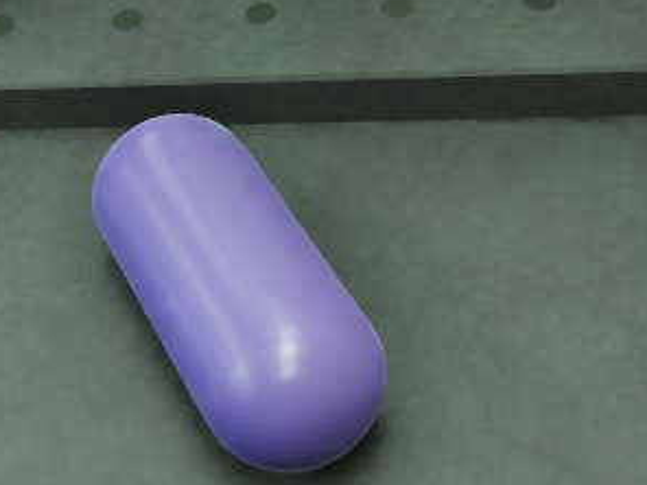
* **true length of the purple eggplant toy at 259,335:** 0.063 m
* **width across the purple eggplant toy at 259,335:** 0.028 m
